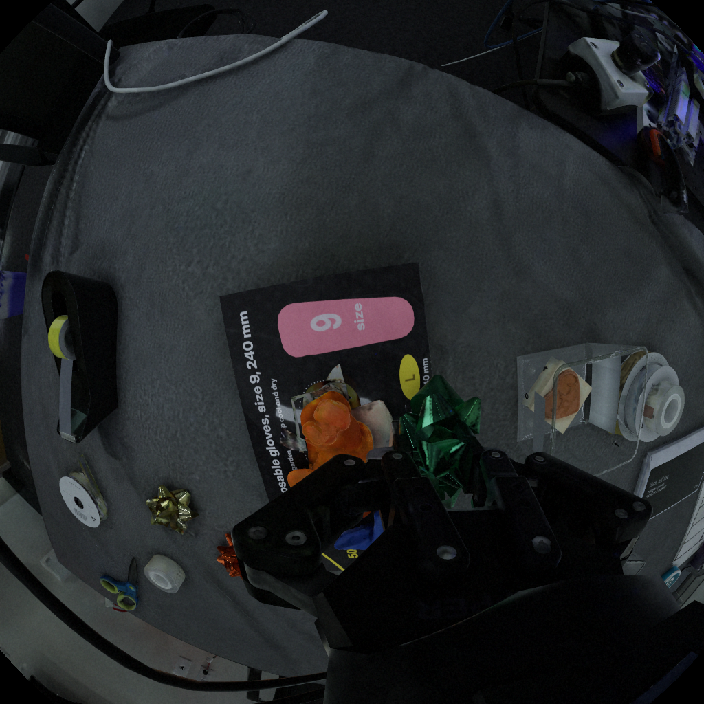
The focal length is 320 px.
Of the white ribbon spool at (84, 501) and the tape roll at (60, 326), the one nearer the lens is the tape roll.
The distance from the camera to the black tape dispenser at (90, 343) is 21.8 cm.
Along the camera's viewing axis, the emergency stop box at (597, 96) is 17.8 cm out.
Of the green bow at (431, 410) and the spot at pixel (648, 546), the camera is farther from the spot at pixel (648, 546).
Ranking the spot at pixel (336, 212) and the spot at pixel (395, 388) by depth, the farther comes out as the spot at pixel (336, 212).
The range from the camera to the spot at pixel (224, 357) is 25.9 cm.
